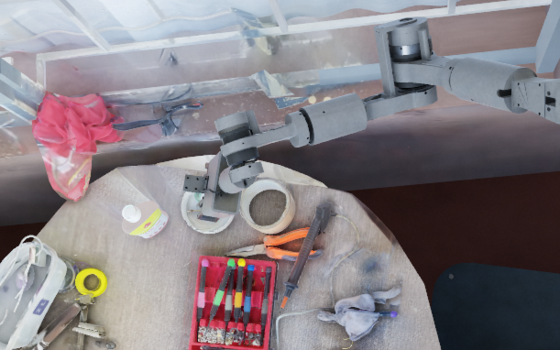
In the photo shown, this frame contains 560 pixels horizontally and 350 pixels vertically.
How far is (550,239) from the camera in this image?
245.2cm

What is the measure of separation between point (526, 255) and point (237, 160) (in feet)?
4.024

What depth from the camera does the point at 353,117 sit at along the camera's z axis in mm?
1478

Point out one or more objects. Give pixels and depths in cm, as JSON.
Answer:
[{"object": "blue-capped screwdriver", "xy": [250, 278], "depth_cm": 176.6}, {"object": "red cloth", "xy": [79, 127], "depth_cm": 175.4}, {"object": "grey cloth", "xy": [358, 322], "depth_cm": 171.8}, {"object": "green screwdriver", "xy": [215, 300], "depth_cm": 175.7}]

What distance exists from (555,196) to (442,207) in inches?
10.71

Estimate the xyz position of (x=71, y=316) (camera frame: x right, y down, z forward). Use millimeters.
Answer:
(-364, 247, 1793)

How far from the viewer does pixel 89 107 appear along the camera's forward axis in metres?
1.777

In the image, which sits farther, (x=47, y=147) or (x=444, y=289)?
(x=444, y=289)

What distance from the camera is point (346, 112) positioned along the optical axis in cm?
147.5

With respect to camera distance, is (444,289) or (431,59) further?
(444,289)

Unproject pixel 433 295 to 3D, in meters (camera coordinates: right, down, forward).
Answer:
(0.332, 0.260, 2.208)

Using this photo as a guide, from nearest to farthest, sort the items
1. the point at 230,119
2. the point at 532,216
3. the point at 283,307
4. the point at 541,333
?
the point at 230,119, the point at 283,307, the point at 541,333, the point at 532,216

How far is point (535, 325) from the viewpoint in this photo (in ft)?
7.115

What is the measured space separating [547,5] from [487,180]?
81.2 cm

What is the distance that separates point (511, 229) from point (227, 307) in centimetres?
96.5

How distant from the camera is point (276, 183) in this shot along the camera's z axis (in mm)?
1733

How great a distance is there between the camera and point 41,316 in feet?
5.880

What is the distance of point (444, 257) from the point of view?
8.128 ft
